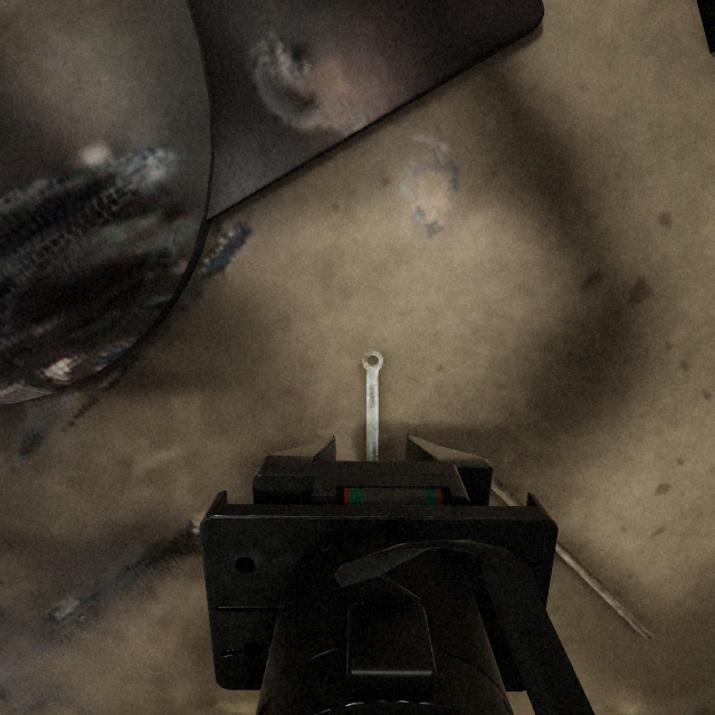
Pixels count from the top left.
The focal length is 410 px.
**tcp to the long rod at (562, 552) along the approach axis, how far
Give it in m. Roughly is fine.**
0.03 m.

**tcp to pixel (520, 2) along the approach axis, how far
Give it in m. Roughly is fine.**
0.02 m.

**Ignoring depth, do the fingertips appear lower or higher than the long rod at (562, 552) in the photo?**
Higher.

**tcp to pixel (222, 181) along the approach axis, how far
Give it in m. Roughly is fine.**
0.02 m.

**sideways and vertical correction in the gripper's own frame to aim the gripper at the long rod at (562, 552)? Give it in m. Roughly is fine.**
0.13 m to the right, 0.09 m down.

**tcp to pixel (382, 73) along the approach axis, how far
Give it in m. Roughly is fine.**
0.02 m.

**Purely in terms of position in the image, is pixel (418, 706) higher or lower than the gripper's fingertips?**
Lower.

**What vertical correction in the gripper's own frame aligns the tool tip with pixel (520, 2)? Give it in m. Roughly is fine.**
0.21 m up.

